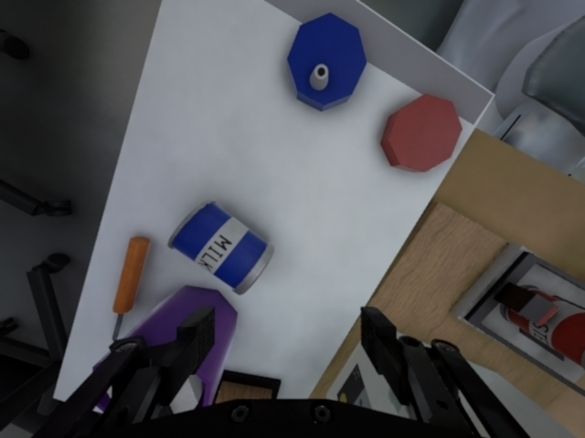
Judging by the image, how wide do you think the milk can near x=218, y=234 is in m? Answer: 0.047 m
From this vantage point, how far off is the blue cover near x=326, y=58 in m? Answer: 0.149 m
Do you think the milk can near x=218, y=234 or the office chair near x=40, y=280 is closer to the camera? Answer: The milk can
